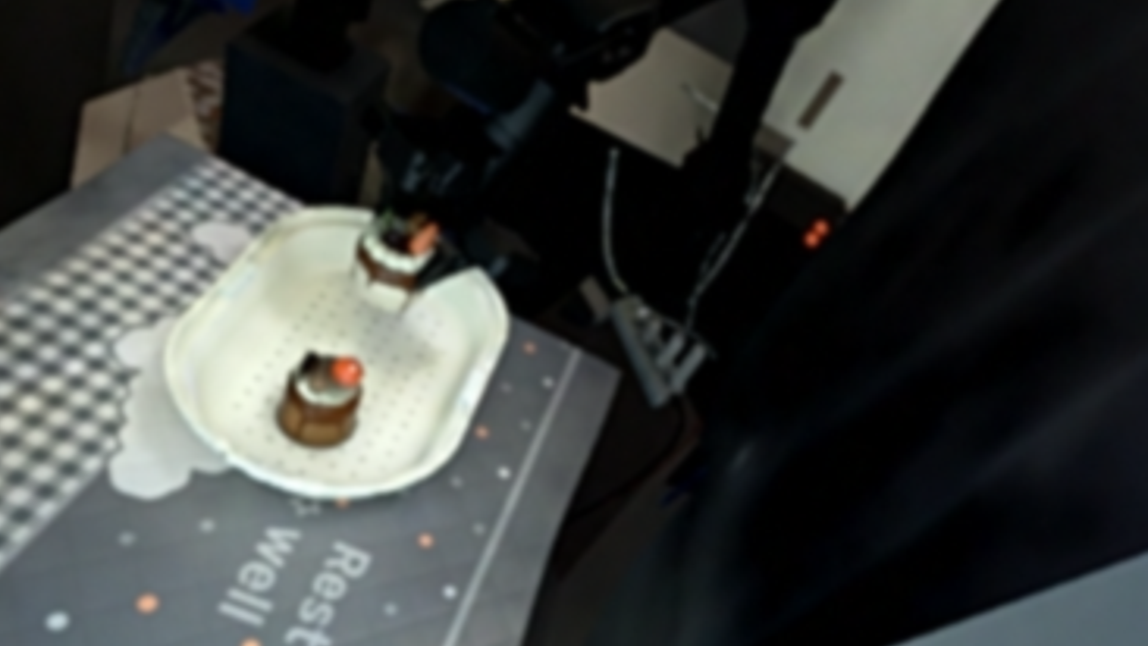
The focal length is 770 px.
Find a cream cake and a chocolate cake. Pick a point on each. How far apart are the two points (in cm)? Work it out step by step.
Cream cake: at (396, 264), depth ≈ 61.4 cm
Chocolate cake: at (337, 390), depth ≈ 57.3 cm
Gap across the image ≈ 10.8 cm
Depth gap = 61.4 - 57.3 = 4.1 cm
Distance = sqrt(gap across the image^2 + depth gap^2) = sqrt(10.8^2 + 4.1^2) = 11.6 cm
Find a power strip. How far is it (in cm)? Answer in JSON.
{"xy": [669, 381], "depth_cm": 128.8}
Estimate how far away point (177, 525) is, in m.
0.523
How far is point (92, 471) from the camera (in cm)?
51.9
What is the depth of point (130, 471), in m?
0.530
